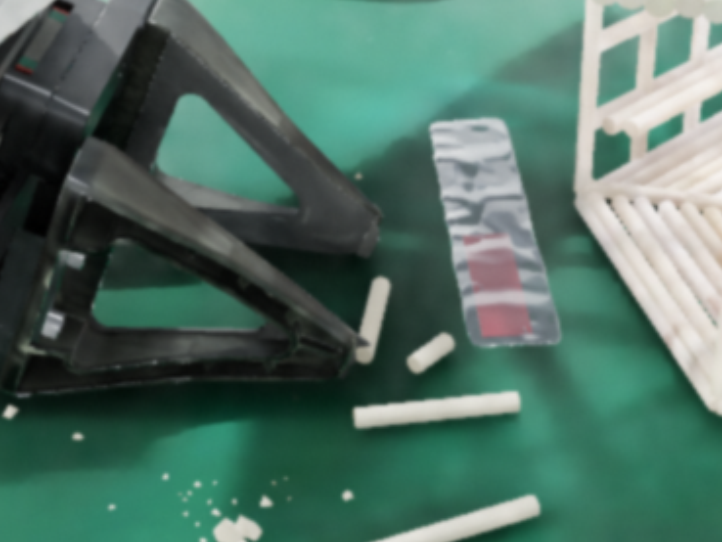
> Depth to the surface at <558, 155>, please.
I'd say 0.482m.
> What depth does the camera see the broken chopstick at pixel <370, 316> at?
I'd say 0.410m.
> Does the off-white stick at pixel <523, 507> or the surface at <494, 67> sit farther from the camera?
I'd go with the surface at <494, 67>.
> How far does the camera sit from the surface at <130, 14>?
Close to 0.406m.
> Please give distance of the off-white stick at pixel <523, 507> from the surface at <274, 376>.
Around 0.071m, point to point.
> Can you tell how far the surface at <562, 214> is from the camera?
The depth is 0.456m.
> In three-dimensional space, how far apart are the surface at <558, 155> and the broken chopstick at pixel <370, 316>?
Close to 0.099m.
